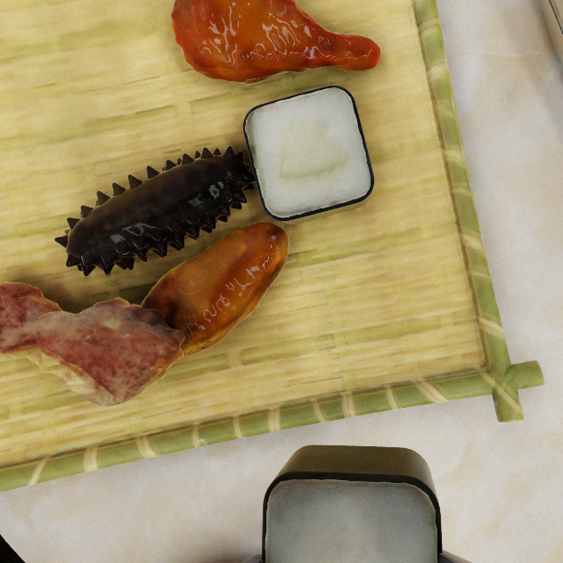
Q1. am i left of the meat at pixel [135, 337]
Answer in JSON.
A1. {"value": false}

Q2. tell me up or down in the wrist image to point at the meat at pixel [135, 337]
Answer in JSON.
A2. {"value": "up"}

Q3. What is the distance that the fingertips are from the orange brown oval food at pixel [195, 310]? Answer in inches. Answer in JSON.
A3. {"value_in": 3.5}

Q4. How far must the fingertips go to be at the black oblong food at pixel [125, 214]? Answer in inches. Answer in JSON.
A4. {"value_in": 4.9}

